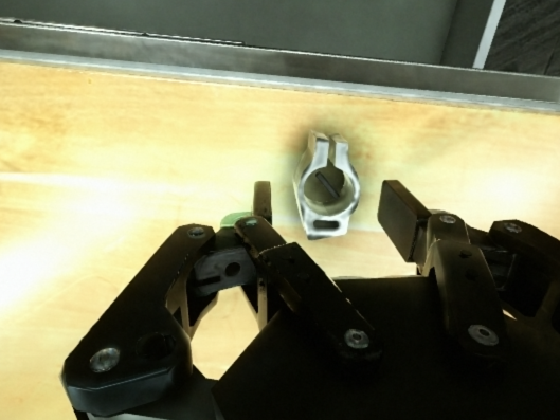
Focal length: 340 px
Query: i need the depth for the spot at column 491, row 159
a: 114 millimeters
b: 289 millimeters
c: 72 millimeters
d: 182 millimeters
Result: d
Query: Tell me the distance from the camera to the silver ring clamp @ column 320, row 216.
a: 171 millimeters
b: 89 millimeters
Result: a
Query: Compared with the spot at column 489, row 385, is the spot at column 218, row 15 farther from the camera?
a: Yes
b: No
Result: a
